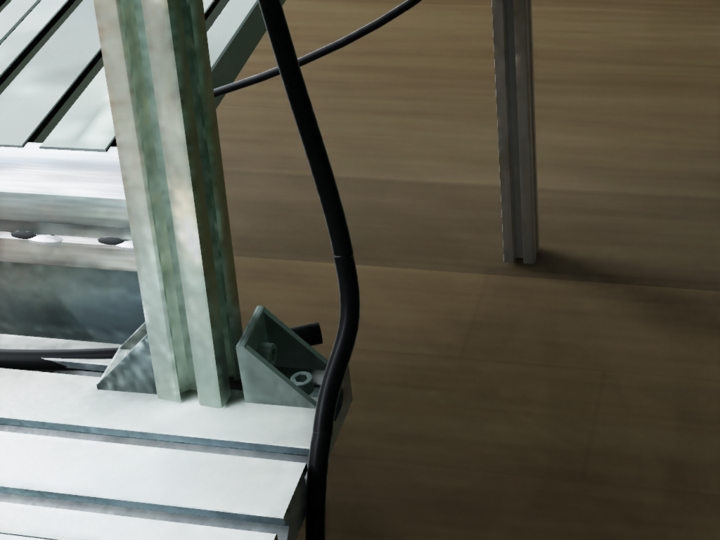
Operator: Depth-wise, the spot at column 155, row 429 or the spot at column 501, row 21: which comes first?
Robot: the spot at column 155, row 429
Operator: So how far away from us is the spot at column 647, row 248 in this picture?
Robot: around 2.02 meters
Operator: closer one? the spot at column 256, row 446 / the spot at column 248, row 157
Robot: the spot at column 256, row 446
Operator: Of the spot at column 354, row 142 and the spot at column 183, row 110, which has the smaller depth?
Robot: the spot at column 183, row 110
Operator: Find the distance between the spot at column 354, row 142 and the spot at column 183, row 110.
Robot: around 1.74 meters
